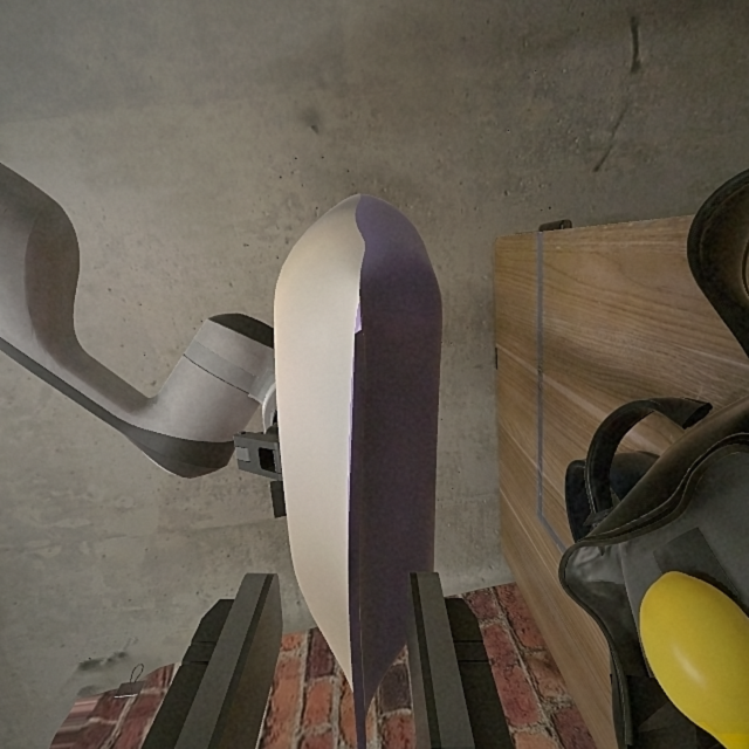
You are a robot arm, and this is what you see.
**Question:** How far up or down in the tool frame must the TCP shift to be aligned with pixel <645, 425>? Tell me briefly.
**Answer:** The gripper should go 0.106 m down.

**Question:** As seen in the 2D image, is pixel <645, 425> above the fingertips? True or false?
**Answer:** True.

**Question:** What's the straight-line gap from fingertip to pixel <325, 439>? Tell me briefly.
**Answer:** About 0.051 m straight-line.

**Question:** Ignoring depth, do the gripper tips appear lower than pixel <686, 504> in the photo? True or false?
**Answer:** True.

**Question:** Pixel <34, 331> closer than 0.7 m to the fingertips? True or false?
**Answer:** true

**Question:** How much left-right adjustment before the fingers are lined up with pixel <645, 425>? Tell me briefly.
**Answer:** From here, 0.285 m right.

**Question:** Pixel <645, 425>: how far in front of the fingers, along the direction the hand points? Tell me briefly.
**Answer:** Around 0.322 m to go.

